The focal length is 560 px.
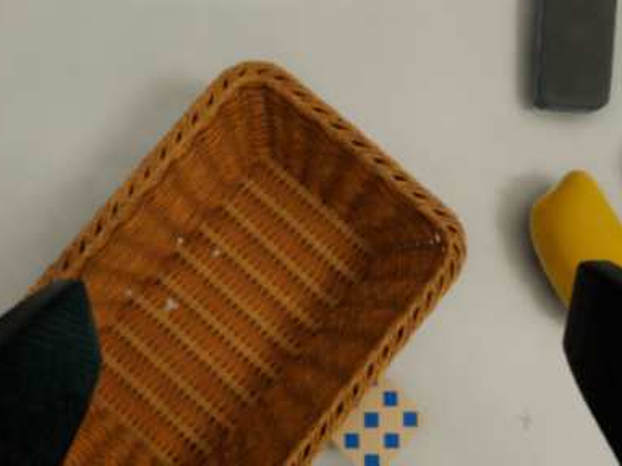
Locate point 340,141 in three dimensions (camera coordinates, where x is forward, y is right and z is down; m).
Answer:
(0.349, 0.019, -0.057)

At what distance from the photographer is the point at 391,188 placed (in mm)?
353

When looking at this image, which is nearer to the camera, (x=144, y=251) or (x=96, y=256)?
(x=96, y=256)

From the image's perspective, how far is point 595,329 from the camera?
0.107 m

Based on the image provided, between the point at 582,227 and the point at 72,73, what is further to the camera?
the point at 72,73

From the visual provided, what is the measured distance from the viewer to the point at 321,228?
1.374 ft

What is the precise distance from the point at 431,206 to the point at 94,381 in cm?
26.3

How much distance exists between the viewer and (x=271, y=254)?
0.414 m

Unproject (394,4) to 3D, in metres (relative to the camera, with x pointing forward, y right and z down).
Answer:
(0.458, 0.068, -0.187)

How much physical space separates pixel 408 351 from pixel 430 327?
0.025 meters

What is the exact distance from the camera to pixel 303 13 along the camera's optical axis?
45.4 centimetres

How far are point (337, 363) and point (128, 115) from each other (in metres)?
0.250

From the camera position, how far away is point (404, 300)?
1.164 ft

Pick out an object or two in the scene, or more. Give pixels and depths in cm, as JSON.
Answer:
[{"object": "dark grey blackboard eraser", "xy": [580, 42], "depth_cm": 43.1}]

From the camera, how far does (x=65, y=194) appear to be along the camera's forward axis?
43.3cm

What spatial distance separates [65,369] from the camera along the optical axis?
0.348ft

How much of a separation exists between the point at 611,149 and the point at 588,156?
0.064ft
